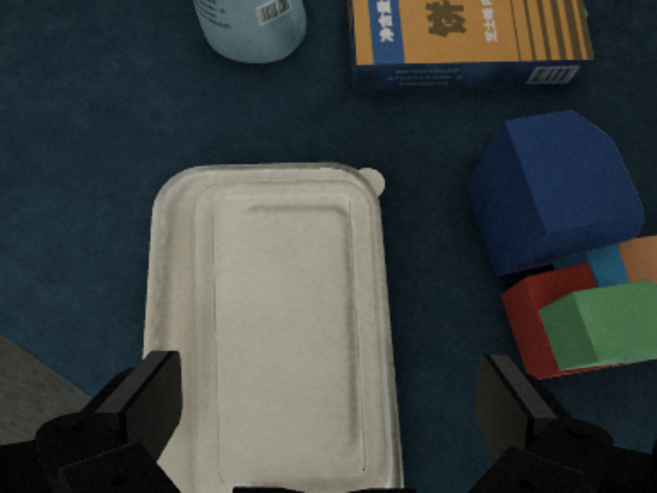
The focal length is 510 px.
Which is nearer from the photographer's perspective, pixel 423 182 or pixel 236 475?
pixel 236 475

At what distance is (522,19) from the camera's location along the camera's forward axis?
1.053 ft

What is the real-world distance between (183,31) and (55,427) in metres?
0.313

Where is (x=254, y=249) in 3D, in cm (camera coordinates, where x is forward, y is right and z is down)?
(24.6, -3.5, 0.1)

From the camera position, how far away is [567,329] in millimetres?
229

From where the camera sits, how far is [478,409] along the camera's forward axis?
5.71 inches

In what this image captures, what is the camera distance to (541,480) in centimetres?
7.8

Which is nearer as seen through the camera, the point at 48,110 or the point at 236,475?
the point at 236,475

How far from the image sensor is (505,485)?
77 mm

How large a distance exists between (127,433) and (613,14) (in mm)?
415

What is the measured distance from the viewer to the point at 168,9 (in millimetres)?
359

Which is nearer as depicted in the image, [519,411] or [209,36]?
[519,411]

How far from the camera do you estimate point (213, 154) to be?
1.058 feet

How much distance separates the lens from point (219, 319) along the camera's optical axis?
234 mm

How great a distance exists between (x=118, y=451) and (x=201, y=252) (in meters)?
0.166

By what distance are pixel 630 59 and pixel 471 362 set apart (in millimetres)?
248

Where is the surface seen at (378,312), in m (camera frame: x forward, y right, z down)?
(0.245, 0.024, 0.032)
